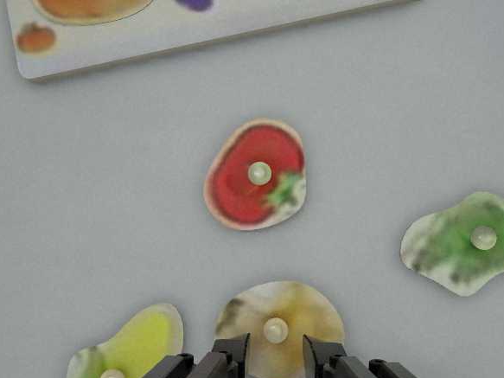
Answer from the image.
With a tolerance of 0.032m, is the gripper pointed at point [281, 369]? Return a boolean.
true
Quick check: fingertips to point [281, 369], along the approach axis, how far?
7mm
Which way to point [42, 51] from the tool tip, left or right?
left
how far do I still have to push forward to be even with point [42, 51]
31mm
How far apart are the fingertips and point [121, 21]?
182mm
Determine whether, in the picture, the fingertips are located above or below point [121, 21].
below
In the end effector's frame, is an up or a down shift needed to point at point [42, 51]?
up
